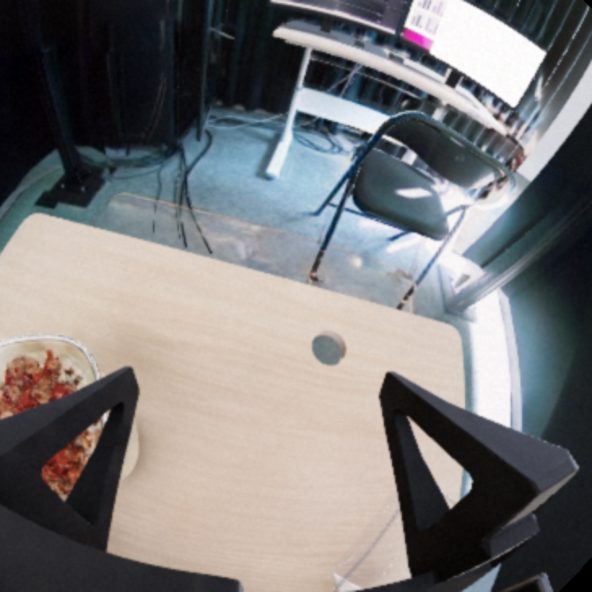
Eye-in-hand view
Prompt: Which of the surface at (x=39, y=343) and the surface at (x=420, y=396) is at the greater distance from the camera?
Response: surface at (x=39, y=343)

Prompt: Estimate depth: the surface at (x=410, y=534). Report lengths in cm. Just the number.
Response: 7.2

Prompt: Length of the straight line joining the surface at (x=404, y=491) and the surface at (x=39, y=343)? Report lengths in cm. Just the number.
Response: 27.3

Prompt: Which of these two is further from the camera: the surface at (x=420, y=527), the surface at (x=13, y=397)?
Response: surface at (x=13, y=397)

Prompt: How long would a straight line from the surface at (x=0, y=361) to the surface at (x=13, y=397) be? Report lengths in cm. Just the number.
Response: 6.0

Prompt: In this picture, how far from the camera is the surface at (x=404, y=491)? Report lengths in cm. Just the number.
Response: 8.3

